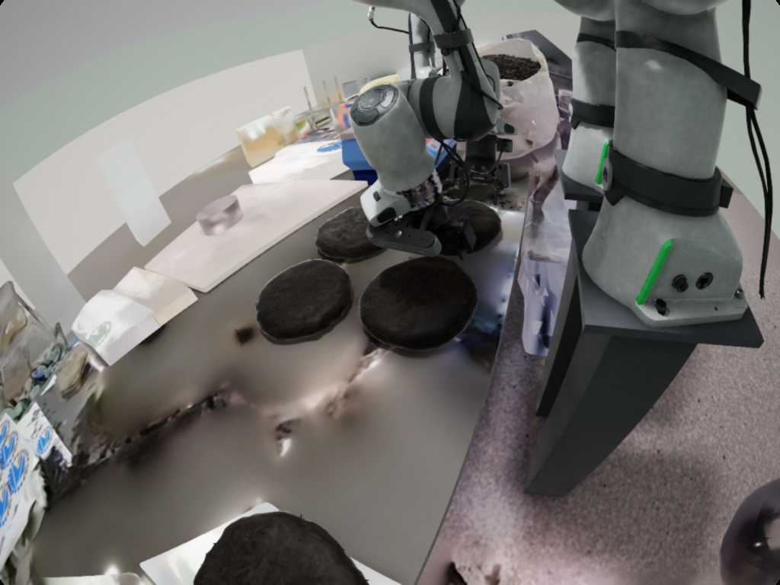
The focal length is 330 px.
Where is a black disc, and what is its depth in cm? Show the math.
Position in the image: (327, 292)
Edge pixels: (258, 326), (347, 274)
Size in the image = sqrt((347 - 258)^2 + (326 - 274)^2) = 103 px
True size: about 19.8 cm
Distance = focal length * true size / size in the image = 330 * 19.8 / 103 = 63.4 cm
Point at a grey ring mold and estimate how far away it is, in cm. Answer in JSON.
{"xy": [221, 218], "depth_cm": 95.4}
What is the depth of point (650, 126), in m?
0.187
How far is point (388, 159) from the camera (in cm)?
40.5
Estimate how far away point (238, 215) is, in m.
1.003
